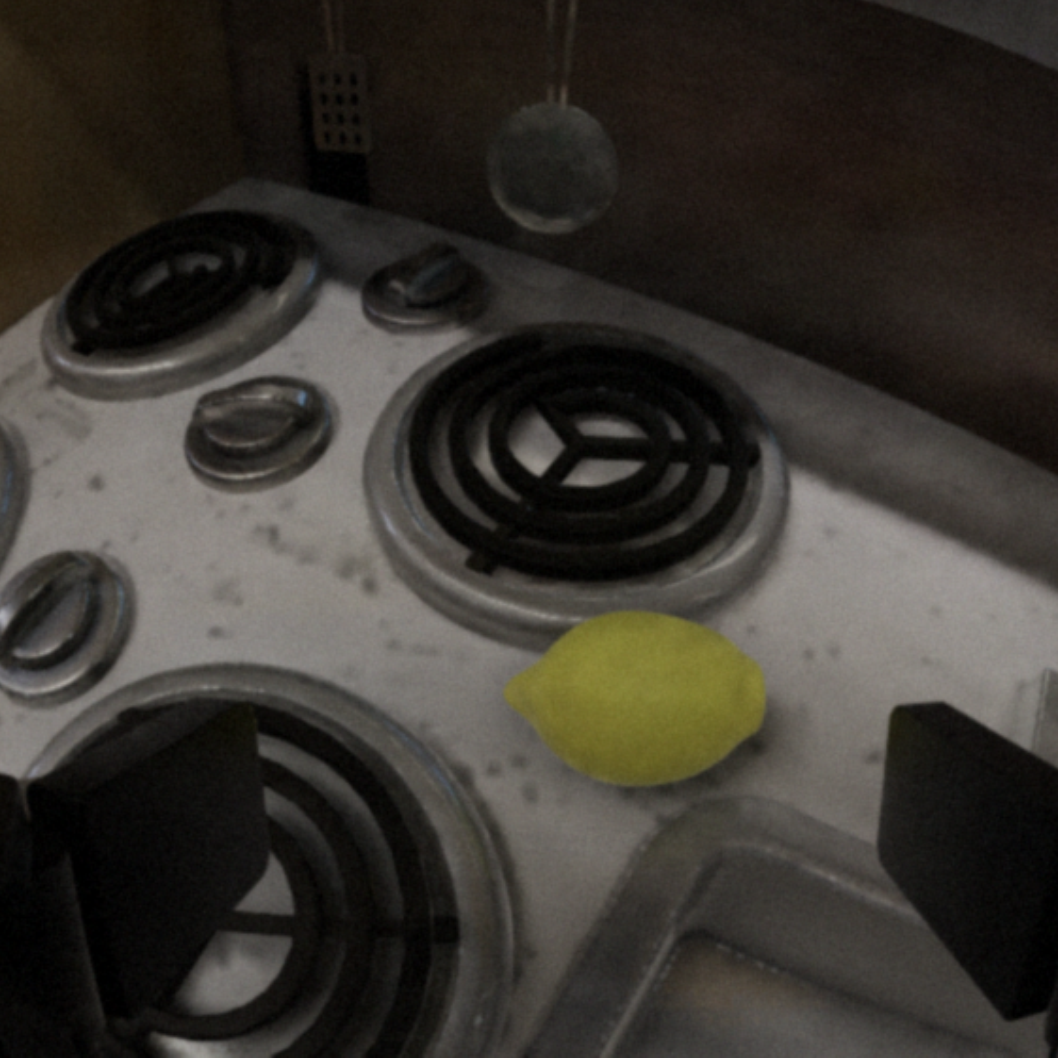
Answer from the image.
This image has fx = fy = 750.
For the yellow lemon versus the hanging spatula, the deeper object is the hanging spatula.
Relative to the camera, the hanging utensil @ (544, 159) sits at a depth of 22cm.
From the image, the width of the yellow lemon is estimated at 4cm.
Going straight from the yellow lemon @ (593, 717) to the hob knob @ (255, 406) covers 15cm.
